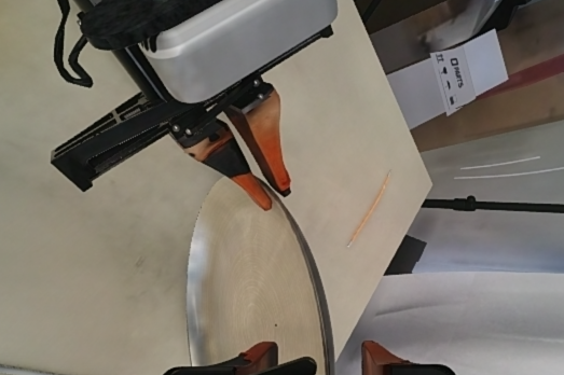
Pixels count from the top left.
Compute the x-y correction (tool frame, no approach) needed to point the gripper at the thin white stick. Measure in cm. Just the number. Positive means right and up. [-27.0, -6.6]
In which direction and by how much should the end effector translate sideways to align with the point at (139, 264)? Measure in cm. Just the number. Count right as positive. -20.8
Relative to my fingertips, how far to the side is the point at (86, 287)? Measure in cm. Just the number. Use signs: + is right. -24.2
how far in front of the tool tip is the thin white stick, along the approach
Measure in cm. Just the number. 13.0
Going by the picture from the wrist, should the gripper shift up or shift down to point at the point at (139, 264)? up
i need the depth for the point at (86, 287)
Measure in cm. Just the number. 35.0
